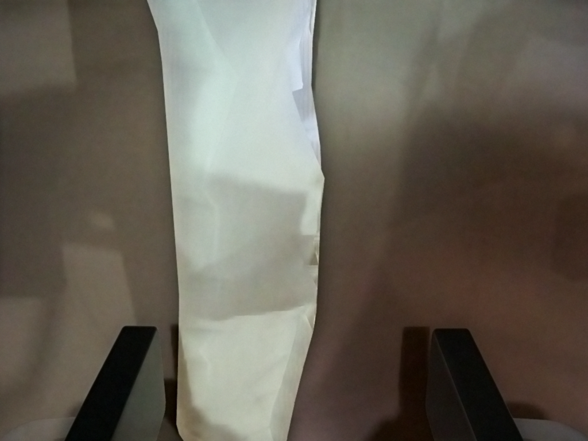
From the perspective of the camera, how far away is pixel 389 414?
17.6 centimetres

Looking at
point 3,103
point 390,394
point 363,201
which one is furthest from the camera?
point 390,394

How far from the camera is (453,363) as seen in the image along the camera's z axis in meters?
0.110

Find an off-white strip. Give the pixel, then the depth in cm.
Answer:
(273, 212), 12.7 cm

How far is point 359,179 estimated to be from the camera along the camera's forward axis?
0.151 metres

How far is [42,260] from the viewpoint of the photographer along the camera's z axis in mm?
156

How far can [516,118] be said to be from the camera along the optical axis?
13.9cm

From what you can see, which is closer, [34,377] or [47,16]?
[47,16]

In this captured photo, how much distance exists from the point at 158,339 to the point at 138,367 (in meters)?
0.015

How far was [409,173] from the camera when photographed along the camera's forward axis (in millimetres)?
150

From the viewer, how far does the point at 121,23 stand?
0.130 metres

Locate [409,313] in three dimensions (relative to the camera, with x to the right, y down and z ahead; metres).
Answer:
(0.032, 0.026, 0.165)

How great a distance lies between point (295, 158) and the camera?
12.1 cm

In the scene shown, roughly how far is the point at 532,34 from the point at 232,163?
68 mm

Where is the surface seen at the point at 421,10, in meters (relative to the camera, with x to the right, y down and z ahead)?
(0.027, -0.045, 0.129)

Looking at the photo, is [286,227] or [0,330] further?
[0,330]

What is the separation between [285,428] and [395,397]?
1.30 inches

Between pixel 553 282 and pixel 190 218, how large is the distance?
0.093m
